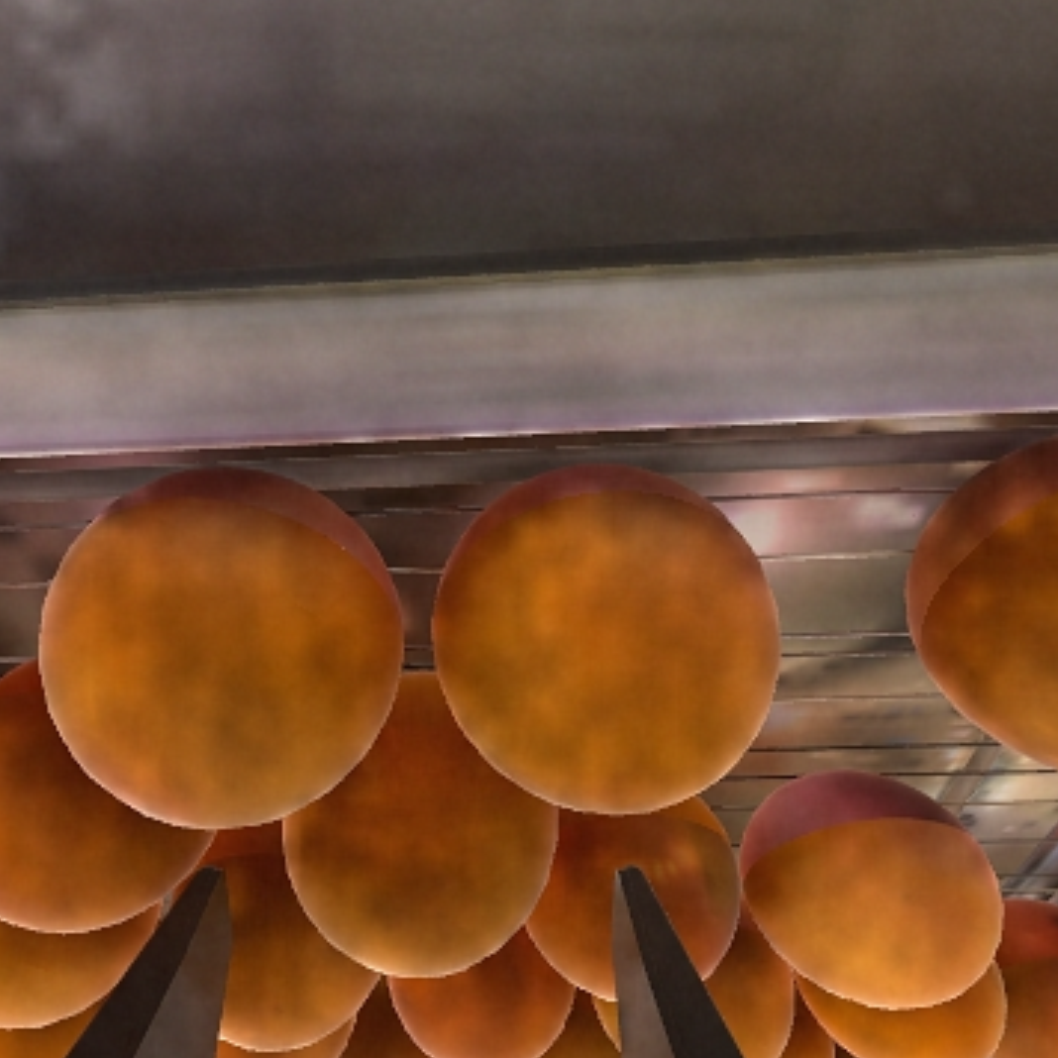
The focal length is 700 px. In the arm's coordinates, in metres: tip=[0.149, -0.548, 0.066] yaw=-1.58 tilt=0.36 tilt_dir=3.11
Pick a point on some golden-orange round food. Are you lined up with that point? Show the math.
Golden-orange round food: pixel (913, 890)
Where the gripper would land: (433, 682)
Offset right in the image ~ 0.071 m
Offset up in the image ~ -0.016 m
Image right, in the arm's axes = (cos(yaw), sin(yaw)) = (cos(-1.58), sin(-1.58)) = (-0.009, -1.000)
Image up, in the arm's axes = (-sin(yaw), cos(yaw)) = (1.000, -0.009)
Move = offset right * image right + offset up * image up = 0.071 * (-0.009, -1.000) + (-0.016) * (1.000, -0.009) = (-0.017, -0.071) m
Target = tip + move = (0.149, -0.548) + (-0.017, -0.071) = (0.132, -0.619) m
Distance to move = sqrt((-0.017)**2 + (-0.071)**2) = 0.073 m
Lined up (within 0.02 m)? 0.073 >= 0.02, so no
